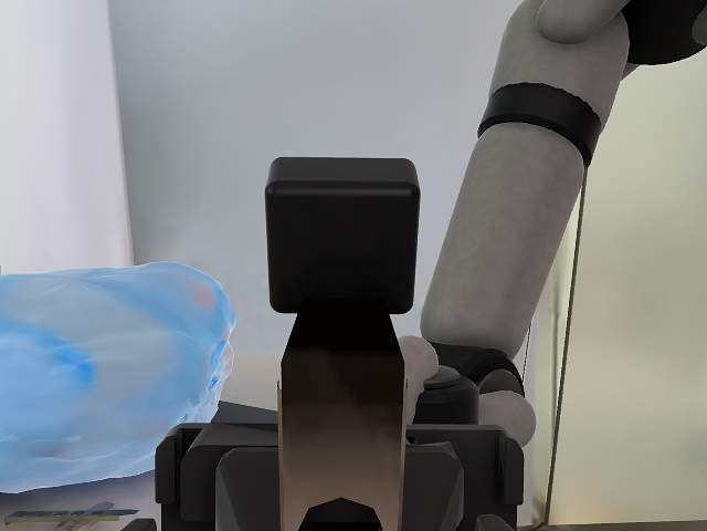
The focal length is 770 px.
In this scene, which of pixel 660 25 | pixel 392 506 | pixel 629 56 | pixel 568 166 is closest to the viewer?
pixel 392 506

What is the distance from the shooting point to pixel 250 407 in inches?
40.05

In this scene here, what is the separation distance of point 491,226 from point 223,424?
0.673 ft

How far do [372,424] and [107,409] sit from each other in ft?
2.096

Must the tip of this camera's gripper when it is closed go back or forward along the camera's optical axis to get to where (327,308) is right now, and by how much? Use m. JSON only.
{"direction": "back", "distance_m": 0.017}

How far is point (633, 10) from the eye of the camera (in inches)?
16.77

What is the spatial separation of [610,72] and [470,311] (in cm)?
15.6

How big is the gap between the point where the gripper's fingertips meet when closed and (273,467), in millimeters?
77

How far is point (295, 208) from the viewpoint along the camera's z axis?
0.673 feet

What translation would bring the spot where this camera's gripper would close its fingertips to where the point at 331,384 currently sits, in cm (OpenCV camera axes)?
(0.2, -2.6, -1.3)

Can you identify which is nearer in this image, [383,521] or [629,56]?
[383,521]

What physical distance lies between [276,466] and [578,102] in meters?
0.287

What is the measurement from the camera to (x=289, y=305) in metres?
0.221

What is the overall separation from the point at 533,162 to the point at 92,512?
516 mm

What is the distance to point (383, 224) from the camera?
20.8cm

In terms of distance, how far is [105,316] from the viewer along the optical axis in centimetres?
81.7

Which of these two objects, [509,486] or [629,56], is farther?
[629,56]

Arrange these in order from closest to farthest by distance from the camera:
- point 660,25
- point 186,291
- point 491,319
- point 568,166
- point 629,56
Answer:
point 491,319
point 568,166
point 660,25
point 629,56
point 186,291

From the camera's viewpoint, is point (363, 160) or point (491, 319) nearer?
point (363, 160)

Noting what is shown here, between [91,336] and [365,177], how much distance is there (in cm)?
64.7

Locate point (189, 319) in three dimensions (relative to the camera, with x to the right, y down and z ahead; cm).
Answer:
(-18.3, 6.0, 86.0)

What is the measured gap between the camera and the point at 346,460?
4.08 inches

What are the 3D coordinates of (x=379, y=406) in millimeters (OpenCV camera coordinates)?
(3, 18, 101)

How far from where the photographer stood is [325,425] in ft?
0.334

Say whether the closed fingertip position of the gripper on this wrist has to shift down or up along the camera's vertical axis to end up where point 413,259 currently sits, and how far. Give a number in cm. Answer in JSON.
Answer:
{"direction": "up", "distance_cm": 4.3}

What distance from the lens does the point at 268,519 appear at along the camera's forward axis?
172 millimetres

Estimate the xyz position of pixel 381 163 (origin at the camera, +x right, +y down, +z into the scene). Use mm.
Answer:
(8, -29, 216)
